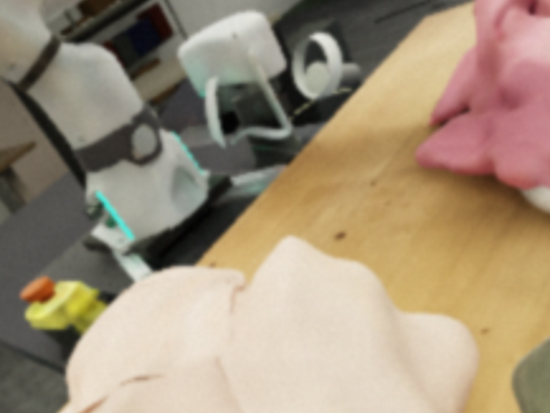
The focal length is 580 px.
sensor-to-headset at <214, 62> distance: 83.1 centimeters
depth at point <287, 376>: 23.6 centimeters
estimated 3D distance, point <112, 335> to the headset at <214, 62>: 61.1 centimeters
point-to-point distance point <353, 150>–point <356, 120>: 8.1 centimeters
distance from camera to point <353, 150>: 61.9 centimeters
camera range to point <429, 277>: 38.3 centimeters
